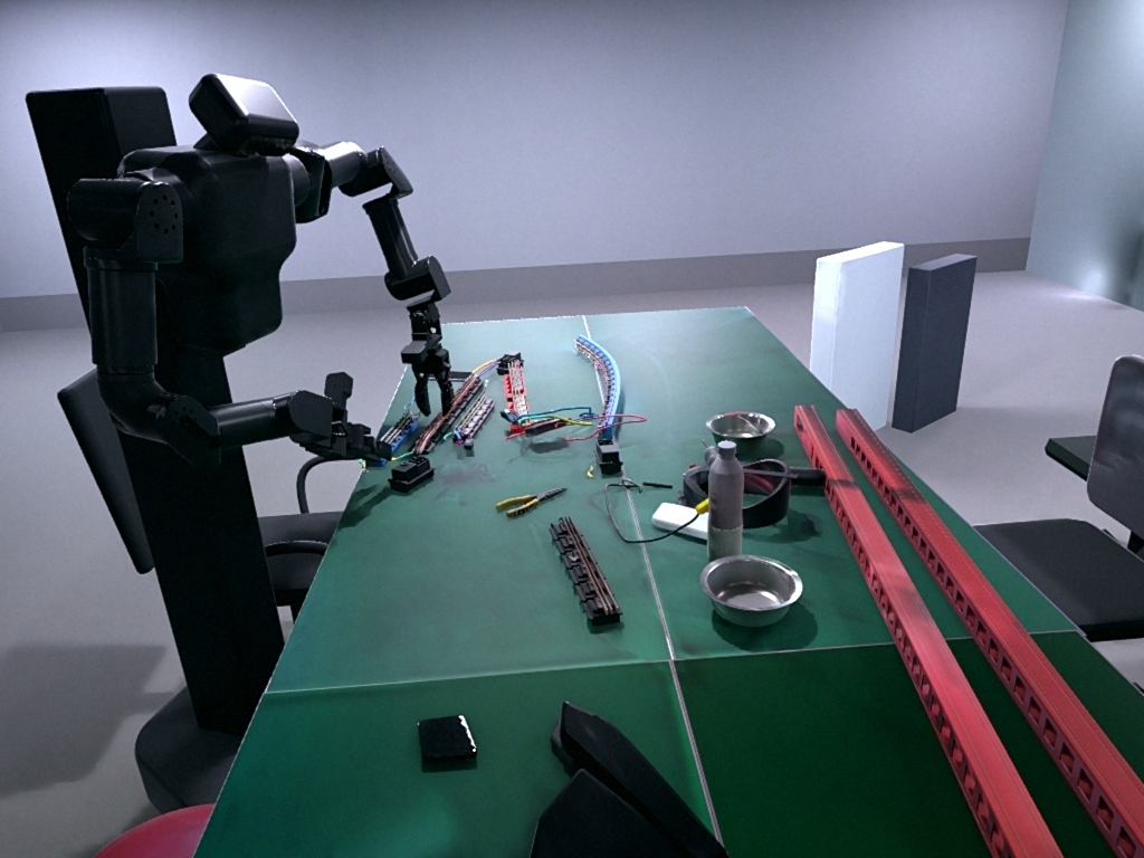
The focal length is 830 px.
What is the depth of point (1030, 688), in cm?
107.5
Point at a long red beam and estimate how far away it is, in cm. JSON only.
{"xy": [922, 658], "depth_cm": 112.7}
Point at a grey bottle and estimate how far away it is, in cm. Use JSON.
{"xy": [720, 485], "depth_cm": 140.6}
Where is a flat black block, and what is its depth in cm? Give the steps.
Location: (459, 743)
Endpoints: (420, 741), (471, 736)
Size in pixels = √((471 - 420)² + (741 - 736)²) = 51 px
True size ≈ 6.6 cm
Distance from the camera = focal length × true size / size in pixels = 830 × 6.6 / 51 = 107.4 cm
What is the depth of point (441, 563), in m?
1.523
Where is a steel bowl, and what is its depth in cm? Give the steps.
Location: (734, 591)
Endpoints: (703, 590), (801, 590)
Size in pixels = 801 - 703 = 98 px
True size ≈ 15.1 cm
Distance from the camera = focal length × true size / size in pixels = 830 × 15.1 / 98 = 127.9 cm
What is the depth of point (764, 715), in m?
1.117
